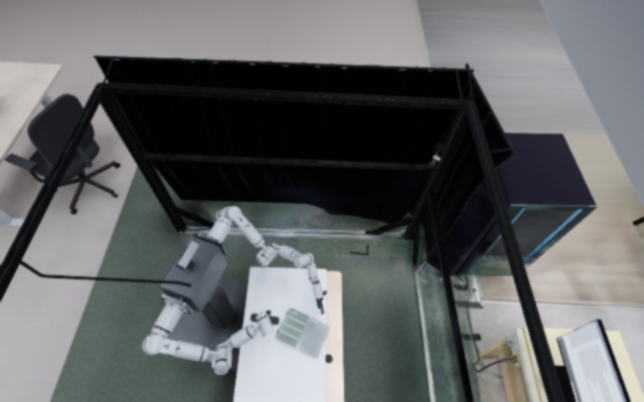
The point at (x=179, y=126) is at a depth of 2.65 meters.
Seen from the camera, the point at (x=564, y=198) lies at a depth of 2.33 meters.
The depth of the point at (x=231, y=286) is 2.86 meters.
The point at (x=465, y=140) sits 2.33 meters from the camera.
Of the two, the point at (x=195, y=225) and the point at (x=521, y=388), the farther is the point at (x=195, y=225).
